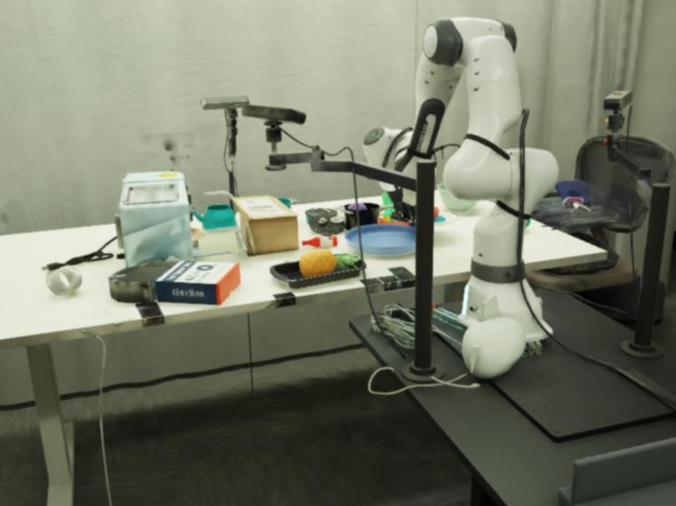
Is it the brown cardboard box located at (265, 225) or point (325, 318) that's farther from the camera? point (325, 318)
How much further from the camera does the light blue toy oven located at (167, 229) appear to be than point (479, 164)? 41 cm
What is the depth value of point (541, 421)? 126 cm
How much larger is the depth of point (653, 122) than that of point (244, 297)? 160 cm
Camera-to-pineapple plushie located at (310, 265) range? 186 cm
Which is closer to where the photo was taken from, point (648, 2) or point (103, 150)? point (103, 150)
